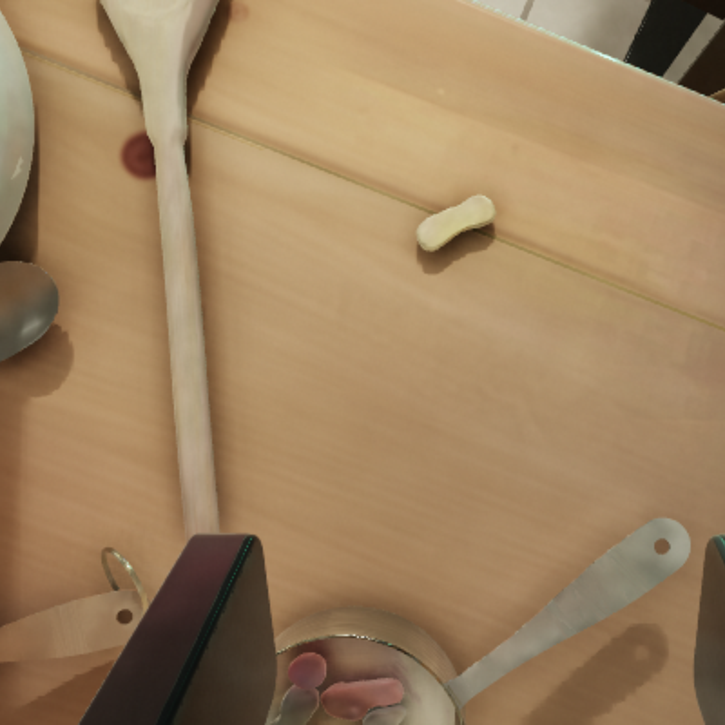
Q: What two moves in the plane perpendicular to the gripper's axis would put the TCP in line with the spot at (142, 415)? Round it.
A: The sideways and vertical offset from the gripper's axis to the spot at (142, 415) is 13 cm to the left and 8 cm down.
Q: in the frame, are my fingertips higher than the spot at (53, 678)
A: Yes.
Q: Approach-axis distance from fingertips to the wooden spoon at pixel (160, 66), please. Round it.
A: I'd say 24 cm.
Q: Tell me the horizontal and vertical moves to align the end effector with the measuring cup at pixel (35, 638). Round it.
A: It needs 15 cm to the left and 13 cm down.
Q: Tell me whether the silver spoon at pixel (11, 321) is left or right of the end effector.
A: Left, I think.
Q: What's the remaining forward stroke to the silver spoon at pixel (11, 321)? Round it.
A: Roughly 21 cm ahead of the tips.
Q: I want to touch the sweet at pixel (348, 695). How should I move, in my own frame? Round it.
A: 5 cm to the left, 17 cm down and 16 cm forward in the hand's frame.
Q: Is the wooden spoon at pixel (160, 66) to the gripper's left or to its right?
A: For the wooden spoon at pixel (160, 66), it's left.
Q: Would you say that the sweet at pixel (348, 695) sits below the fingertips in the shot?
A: Yes.
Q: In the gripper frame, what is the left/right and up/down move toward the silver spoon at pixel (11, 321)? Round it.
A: The alignment correction needed for the silver spoon at pixel (11, 321) in the gripper frame is 17 cm to the left and 4 cm down.
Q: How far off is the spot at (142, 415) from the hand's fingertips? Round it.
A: 26 cm.
